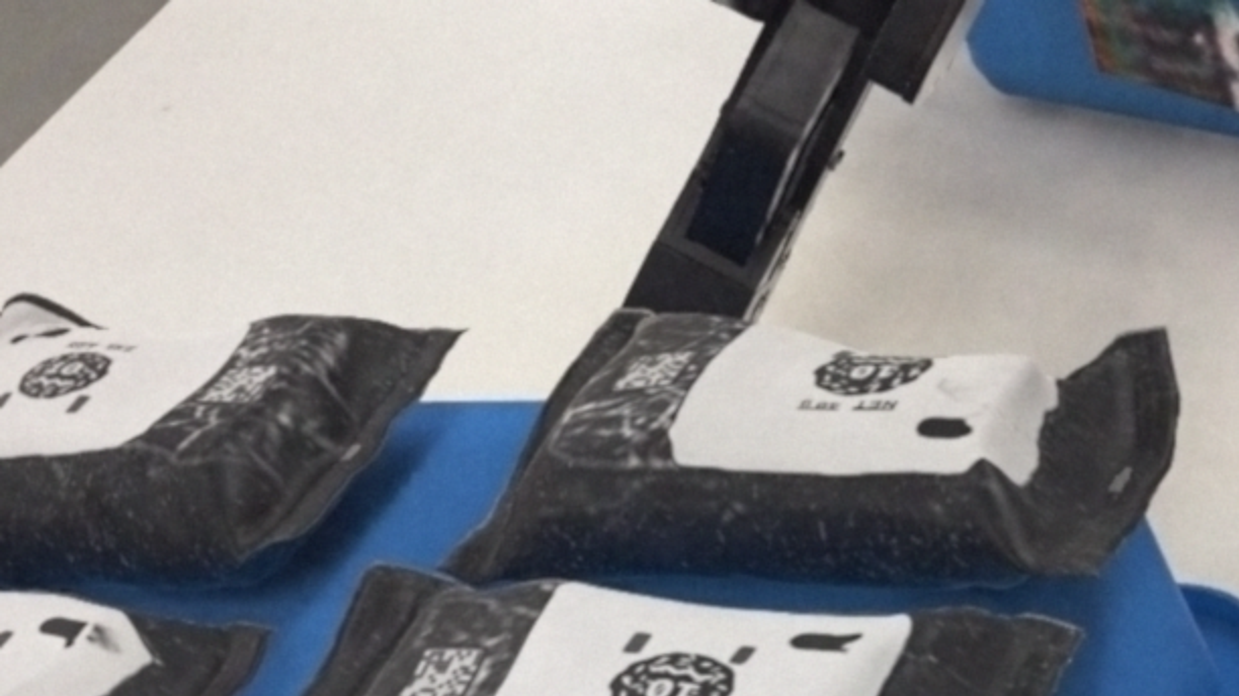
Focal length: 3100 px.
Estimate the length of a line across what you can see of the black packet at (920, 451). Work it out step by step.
Actual size ≈ 13.7 cm
Opposite edges: (522, 445), (1173, 455)
Apparent size = sqrt((1173 - 522)^2 + (455 - 445)^2) = 651 px
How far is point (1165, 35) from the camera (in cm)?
88.6
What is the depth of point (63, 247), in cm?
100.0
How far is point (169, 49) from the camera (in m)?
1.12
